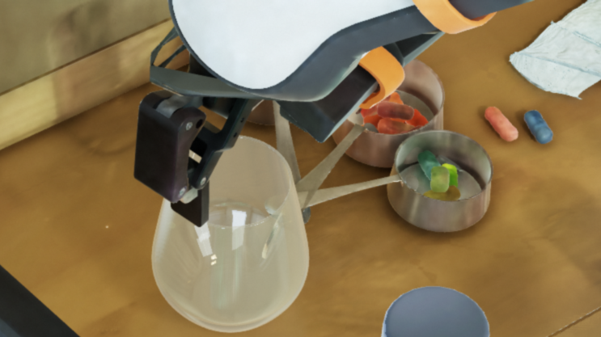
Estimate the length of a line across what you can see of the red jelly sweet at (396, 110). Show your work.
Real size ≈ 2.3 cm
Edges: (377, 108), (414, 112)
Size in the image = √((414 - 377)² + (112 - 108)²) = 37 px
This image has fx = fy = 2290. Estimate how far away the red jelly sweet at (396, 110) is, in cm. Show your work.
Depth = focal length · real size / size in the image = 2290 · 2.3 / 37 = 142.4 cm
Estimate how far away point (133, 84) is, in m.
1.470
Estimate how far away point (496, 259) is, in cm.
139.9
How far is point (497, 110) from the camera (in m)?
1.466
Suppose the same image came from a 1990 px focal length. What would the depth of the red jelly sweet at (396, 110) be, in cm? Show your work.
Depth = focal length · real size / size in the image = 1990 · 2.3 / 37 = 123.7 cm
